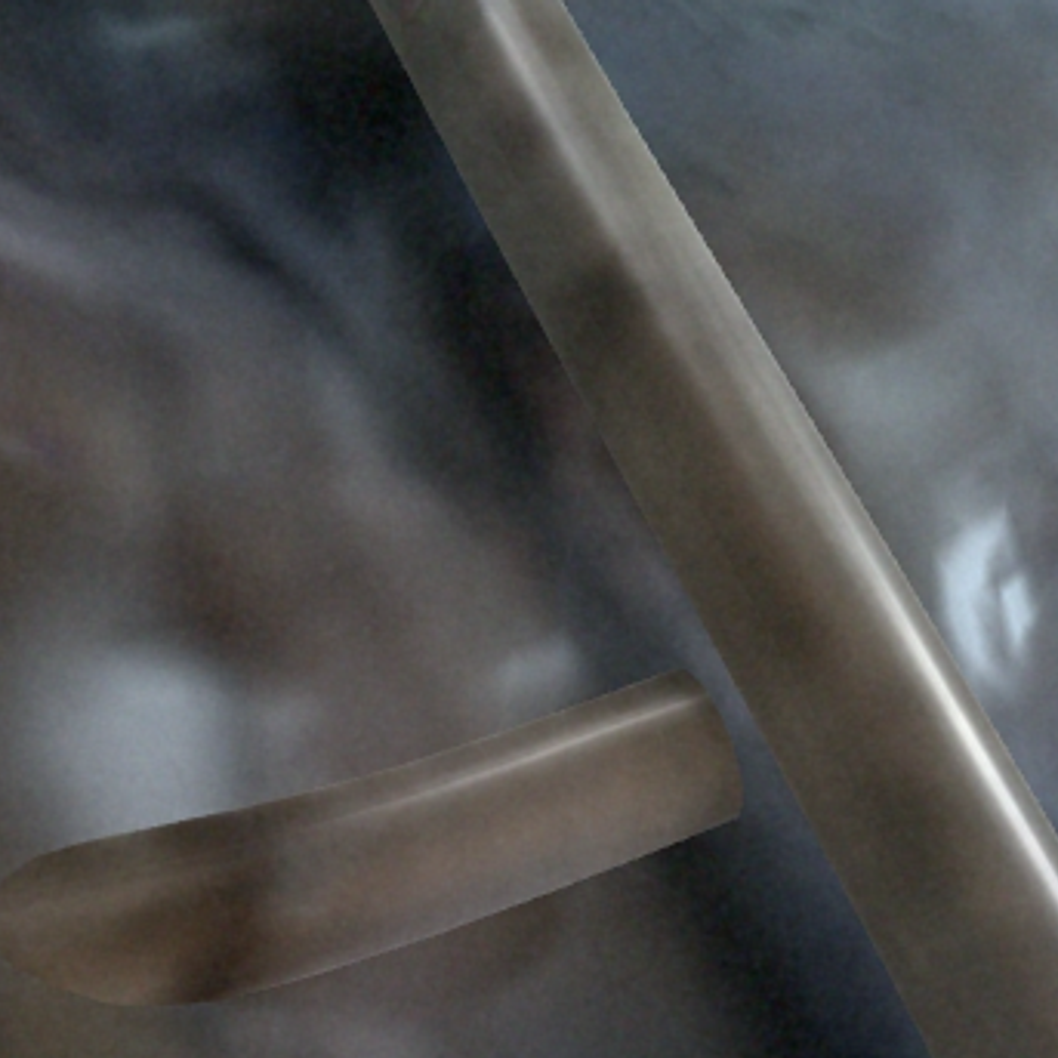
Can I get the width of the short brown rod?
roughly 35 mm
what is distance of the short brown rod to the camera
roughly 332 mm
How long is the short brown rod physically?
roughly 145 mm
